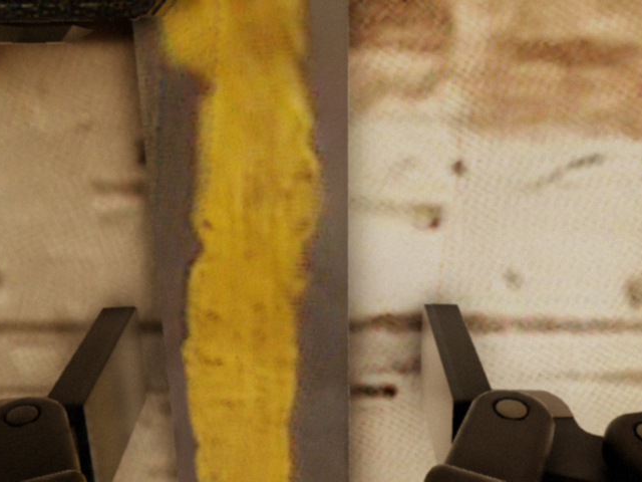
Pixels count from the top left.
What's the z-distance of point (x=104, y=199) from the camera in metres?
0.149m.

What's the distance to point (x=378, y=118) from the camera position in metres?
0.144m.

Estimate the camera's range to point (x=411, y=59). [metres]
0.140m.

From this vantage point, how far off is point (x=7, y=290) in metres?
0.155m.

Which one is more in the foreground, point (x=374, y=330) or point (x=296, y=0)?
Point (x=296, y=0).

